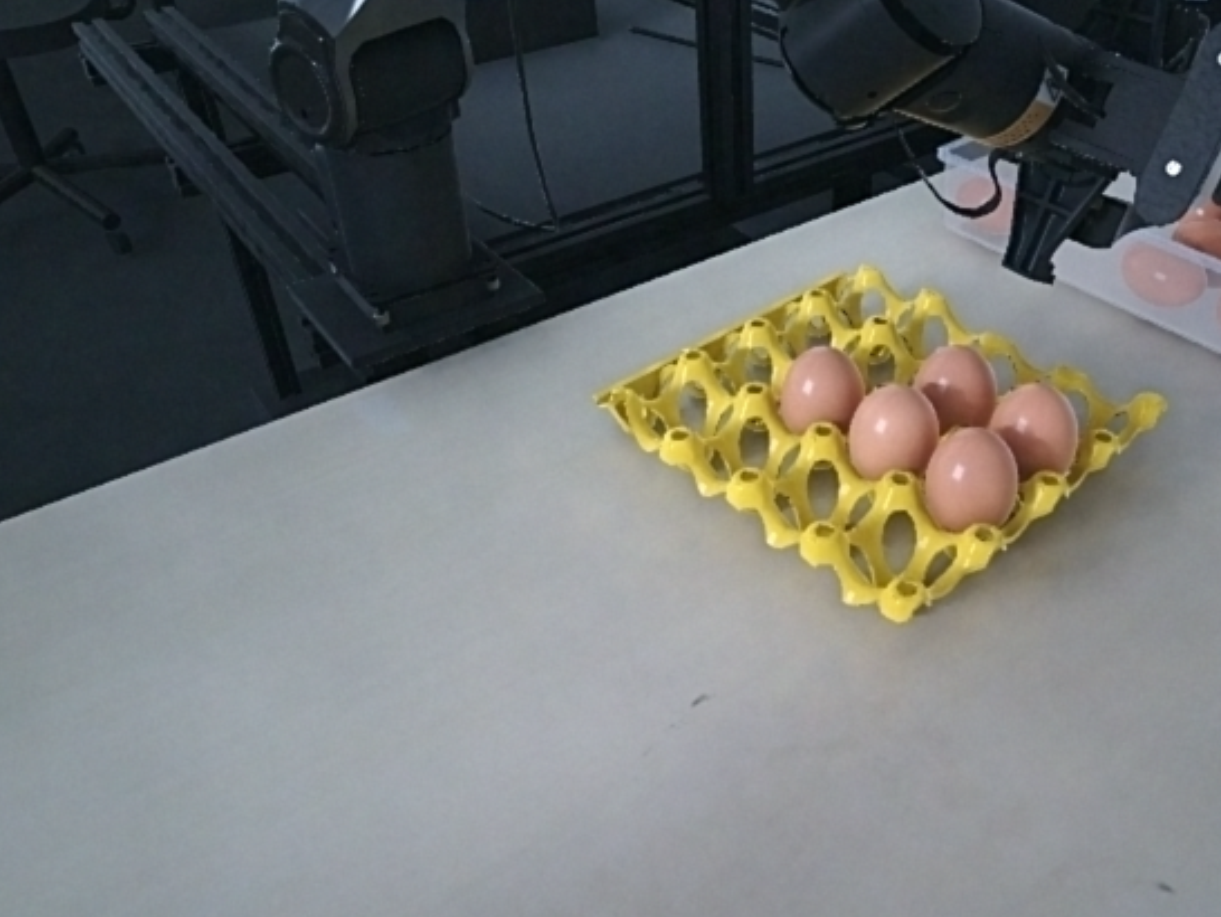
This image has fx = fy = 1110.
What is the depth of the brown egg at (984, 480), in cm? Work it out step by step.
Real size: about 4.0 cm
Edges: (925, 480), (1017, 480)
Size in the image = 1017 - 925 = 92 px
Distance = focal length * real size / size in the image = 1110 * 4.0 / 92 = 48.3 cm
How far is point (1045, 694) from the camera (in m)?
0.464
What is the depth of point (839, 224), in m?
0.822
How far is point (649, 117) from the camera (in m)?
1.022
